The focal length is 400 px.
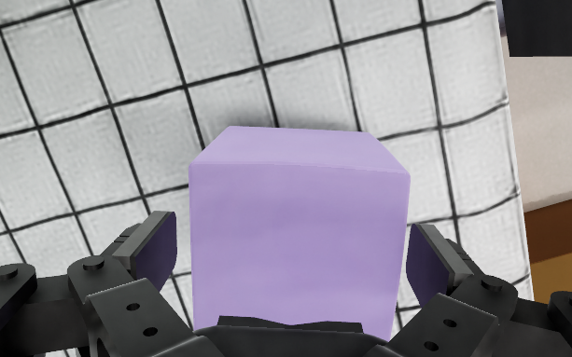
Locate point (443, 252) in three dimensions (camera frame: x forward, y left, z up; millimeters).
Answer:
(121, -47, -22)

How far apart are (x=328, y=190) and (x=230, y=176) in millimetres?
31

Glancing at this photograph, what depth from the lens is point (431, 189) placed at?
19.6 centimetres

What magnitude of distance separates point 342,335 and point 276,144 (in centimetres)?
8.4

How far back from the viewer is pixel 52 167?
0.20m

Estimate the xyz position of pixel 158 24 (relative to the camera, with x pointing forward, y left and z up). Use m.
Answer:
(0.179, 0.057, 0.069)

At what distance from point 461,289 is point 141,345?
0.243 feet

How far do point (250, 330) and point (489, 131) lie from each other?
155mm

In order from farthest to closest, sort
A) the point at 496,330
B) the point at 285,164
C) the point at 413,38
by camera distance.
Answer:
the point at 413,38 > the point at 285,164 > the point at 496,330

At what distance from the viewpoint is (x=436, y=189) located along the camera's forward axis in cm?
19.6

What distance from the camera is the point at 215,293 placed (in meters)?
0.14

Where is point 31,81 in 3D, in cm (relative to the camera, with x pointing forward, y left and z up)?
(18.8, 11.9, 4.6)

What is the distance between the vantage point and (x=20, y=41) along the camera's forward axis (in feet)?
0.60

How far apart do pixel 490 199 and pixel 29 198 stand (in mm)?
230

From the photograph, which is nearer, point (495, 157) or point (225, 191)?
point (225, 191)

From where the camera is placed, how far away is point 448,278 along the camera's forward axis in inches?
4.33

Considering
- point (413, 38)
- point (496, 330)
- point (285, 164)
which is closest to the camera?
point (496, 330)

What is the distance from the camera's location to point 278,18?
0.578 ft

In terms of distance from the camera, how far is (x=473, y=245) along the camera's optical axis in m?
0.20

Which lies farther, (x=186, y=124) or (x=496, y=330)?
(x=186, y=124)

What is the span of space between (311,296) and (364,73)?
0.10 m

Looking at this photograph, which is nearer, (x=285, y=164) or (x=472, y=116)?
(x=285, y=164)

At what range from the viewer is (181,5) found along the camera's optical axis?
6.93 inches
